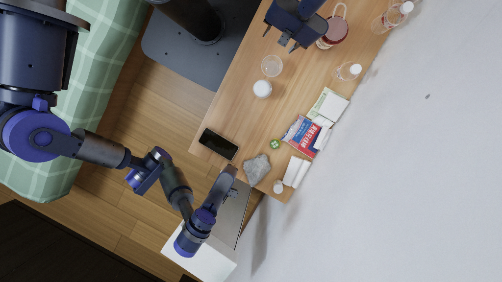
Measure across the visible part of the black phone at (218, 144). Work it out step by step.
Real size ≈ 16.4 cm
Opposite edges: (201, 134), (235, 154)
Size in the image = √((235 − 201)² + (154 − 134)²) = 39 px
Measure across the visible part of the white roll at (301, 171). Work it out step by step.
Real size ≈ 12.5 cm
Opposite edges: (294, 188), (307, 160)
Size in the image = √((307 − 294)² + (188 − 160)²) = 31 px
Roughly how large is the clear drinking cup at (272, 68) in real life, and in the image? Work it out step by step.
Real size ≈ 8.3 cm
Opposite edges: (272, 54), (272, 77)
Size in the image = 77 − 54 = 23 px
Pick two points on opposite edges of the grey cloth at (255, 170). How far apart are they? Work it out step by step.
Real size ≈ 11.0 cm
Opposite edges: (246, 174), (270, 165)
Size in the image = √((270 − 246)² + (174 − 165)²) = 26 px
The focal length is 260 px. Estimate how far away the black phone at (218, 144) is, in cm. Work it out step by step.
Depth = focal length × real size / size in the image = 260 × 16.4 / 39 = 109.3 cm
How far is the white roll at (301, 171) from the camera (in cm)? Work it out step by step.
Depth = focal length × real size / size in the image = 260 × 12.5 / 31 = 104.8 cm
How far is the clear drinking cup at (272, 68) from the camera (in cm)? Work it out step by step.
Depth = focal length × real size / size in the image = 260 × 8.3 / 23 = 93.8 cm
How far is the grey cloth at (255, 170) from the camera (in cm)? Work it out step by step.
Depth = focal length × real size / size in the image = 260 × 11.0 / 26 = 110.0 cm
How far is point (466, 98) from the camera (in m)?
0.413
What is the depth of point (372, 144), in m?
0.640
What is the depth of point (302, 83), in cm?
102.4
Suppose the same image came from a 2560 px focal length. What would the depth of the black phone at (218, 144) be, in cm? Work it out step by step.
Depth = focal length × real size / size in the image = 2560 × 16.4 / 39 = 1076.5 cm
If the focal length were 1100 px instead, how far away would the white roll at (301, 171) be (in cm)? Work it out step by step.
Depth = focal length × real size / size in the image = 1100 × 12.5 / 31 = 443.5 cm
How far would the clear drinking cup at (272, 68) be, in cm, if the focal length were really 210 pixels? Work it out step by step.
Depth = focal length × real size / size in the image = 210 × 8.3 / 23 = 75.8 cm
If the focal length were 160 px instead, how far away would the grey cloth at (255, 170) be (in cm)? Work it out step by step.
Depth = focal length × real size / size in the image = 160 × 11.0 / 26 = 67.7 cm
